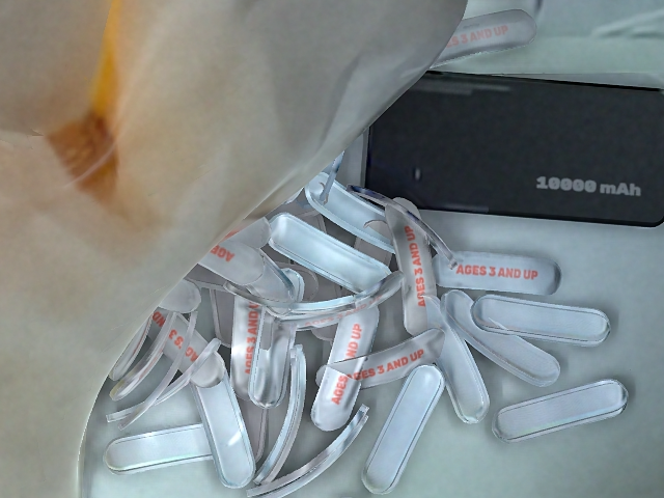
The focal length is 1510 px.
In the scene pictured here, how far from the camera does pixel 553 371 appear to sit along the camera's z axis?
79.9 cm

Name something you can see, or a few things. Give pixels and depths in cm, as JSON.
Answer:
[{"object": "label strip", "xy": [396, 435], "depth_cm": 80.2}, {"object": "plastic strip", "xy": [139, 444], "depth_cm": 79.6}]

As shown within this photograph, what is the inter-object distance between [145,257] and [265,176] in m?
0.068

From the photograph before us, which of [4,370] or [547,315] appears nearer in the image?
[4,370]

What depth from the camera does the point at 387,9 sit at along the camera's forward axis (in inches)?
25.27

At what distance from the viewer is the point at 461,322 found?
799 mm

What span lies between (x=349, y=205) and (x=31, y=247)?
215 millimetres

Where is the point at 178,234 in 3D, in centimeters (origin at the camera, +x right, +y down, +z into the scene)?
(-7.0, -0.6, 68.8)

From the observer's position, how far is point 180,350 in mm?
783

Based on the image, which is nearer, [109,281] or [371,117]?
[109,281]

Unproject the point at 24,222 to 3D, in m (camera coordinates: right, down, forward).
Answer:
(-0.129, -0.011, 0.632)

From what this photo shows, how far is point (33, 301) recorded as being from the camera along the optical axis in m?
0.656

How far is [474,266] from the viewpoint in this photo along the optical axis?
80.5cm

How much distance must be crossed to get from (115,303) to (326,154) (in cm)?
13.0

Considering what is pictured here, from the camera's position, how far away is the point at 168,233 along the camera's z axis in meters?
0.684

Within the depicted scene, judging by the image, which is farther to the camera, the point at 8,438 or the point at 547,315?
the point at 547,315

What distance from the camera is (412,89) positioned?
2.670 ft

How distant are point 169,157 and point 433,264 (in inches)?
7.94
